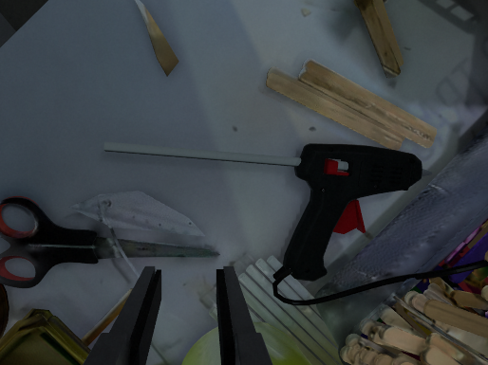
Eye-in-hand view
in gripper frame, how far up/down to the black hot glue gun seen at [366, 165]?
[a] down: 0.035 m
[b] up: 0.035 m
b
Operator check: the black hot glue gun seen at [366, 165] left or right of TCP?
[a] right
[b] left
a
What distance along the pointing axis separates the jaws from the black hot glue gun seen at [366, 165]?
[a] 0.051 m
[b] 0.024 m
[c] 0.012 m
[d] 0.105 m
d
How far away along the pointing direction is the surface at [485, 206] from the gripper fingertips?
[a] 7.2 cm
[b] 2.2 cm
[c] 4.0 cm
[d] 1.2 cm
a
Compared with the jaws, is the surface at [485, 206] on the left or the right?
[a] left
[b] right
b
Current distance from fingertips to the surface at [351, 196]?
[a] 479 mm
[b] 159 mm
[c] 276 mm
b
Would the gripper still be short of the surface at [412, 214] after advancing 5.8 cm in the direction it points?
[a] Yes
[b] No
a
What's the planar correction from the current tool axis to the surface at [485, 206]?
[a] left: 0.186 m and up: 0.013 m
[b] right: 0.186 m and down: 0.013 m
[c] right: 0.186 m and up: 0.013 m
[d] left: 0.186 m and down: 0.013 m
c
